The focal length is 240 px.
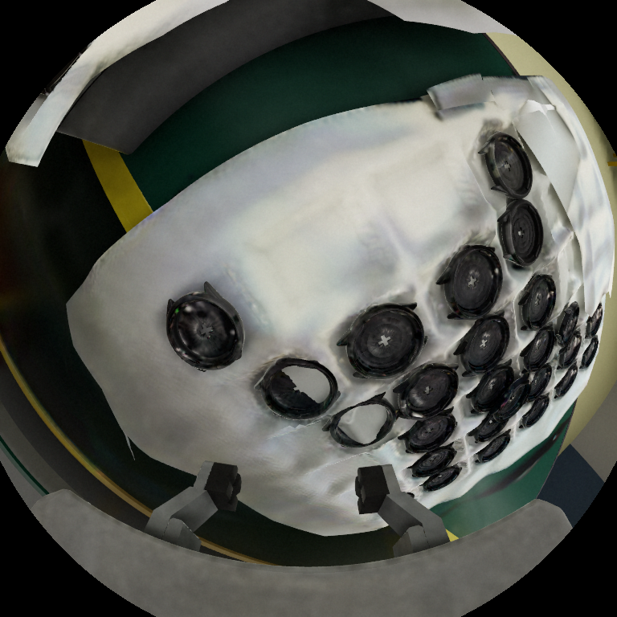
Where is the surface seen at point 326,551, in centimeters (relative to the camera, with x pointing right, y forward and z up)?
(3.6, 28.9, -47.7)

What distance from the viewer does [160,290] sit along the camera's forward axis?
112 mm

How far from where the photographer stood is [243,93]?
0.094 m

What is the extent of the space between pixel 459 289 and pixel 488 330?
45 mm

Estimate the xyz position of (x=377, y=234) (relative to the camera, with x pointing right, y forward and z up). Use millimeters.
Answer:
(33, 107, 35)

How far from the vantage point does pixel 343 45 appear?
0.082m

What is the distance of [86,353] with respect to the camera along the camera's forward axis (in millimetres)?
130

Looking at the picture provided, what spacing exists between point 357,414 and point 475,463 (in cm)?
20.8

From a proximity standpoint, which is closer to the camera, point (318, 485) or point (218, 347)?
point (218, 347)

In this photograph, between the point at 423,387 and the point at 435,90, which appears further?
the point at 423,387

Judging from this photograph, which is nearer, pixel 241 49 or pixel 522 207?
pixel 241 49

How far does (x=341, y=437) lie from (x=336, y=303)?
9.7cm

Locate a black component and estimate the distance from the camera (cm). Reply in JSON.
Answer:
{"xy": [384, 431], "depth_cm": 14.7}

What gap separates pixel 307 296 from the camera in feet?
0.403

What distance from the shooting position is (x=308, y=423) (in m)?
0.143

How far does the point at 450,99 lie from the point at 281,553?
0.668m

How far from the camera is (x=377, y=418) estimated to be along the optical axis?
148 mm

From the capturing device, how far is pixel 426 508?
5.6cm
